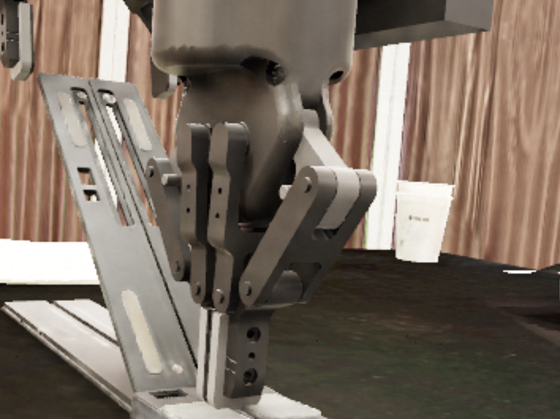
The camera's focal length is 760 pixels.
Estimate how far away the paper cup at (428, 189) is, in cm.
94.6
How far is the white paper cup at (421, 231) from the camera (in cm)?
99.0
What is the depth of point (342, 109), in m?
1.313
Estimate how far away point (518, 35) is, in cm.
130.5
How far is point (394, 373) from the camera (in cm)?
41.3
